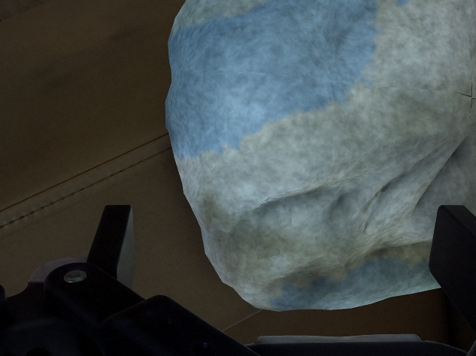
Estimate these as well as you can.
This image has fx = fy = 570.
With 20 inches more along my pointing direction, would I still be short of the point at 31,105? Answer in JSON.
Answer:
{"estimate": false}
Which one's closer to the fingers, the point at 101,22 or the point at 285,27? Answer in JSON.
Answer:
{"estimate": "point at 285,27"}
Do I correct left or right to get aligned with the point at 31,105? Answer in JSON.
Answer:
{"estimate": "left"}
